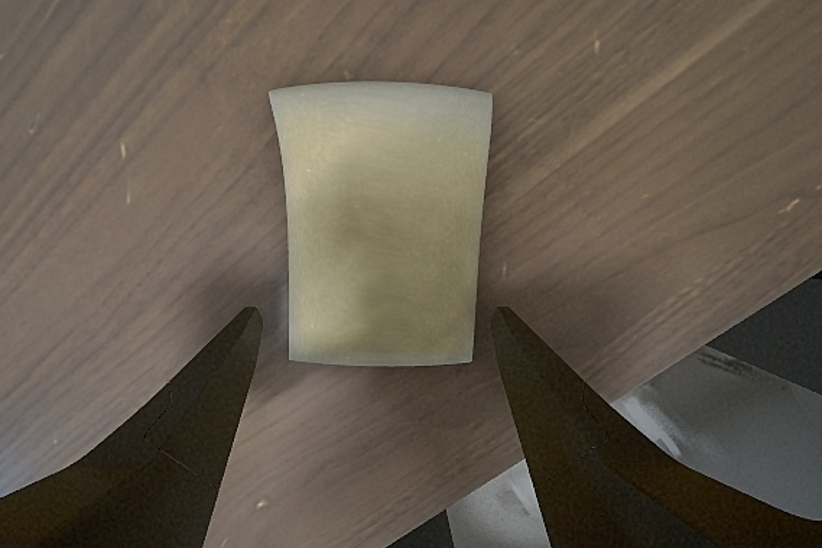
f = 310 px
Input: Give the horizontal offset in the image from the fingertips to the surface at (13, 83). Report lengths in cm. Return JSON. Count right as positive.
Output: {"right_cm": -14.0}
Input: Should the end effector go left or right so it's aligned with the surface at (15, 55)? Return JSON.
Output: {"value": "left"}
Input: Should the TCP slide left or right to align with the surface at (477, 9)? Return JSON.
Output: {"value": "right"}
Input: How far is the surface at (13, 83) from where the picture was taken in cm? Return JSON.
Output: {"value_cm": 11.8}
